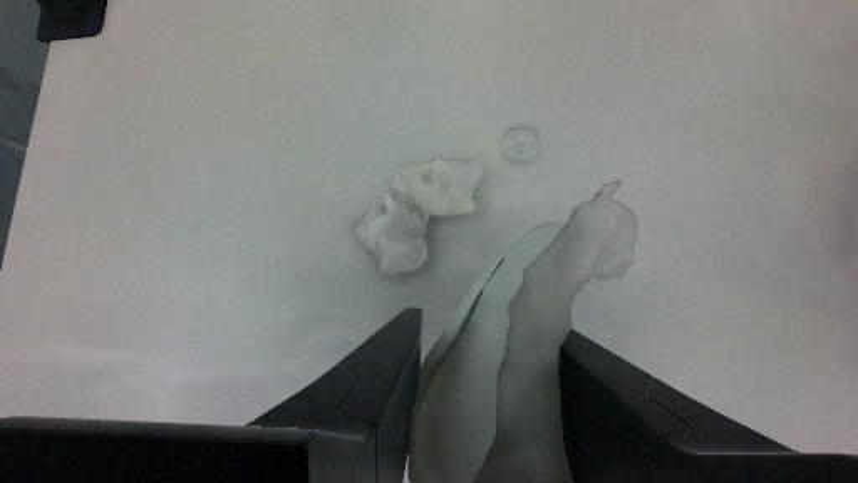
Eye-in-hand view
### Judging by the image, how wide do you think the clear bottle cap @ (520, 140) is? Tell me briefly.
Just about 3.1 cm.

